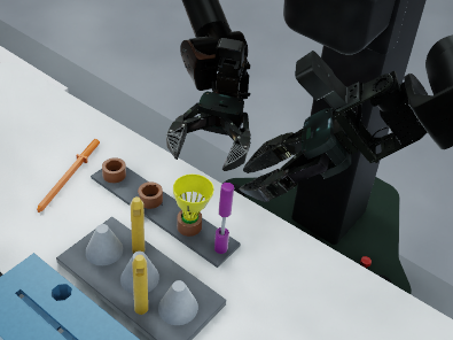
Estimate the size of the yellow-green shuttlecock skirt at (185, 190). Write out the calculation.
Real size ≈ 6.9 cm
Edges: (174, 181), (206, 206)
Size in the image = √((206 − 174)² + (206 − 181)²) = 41 px
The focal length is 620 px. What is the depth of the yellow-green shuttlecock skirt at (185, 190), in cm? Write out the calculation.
Depth = focal length × real size ÷ size in the image = 620 × 6.9 ÷ 41 = 104.3 cm
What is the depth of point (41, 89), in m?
1.325
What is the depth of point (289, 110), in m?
2.607
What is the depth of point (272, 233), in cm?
106.9
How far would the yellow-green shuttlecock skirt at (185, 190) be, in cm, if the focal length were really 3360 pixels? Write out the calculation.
Depth = focal length × real size ÷ size in the image = 3360 × 6.9 ÷ 41 = 565.5 cm
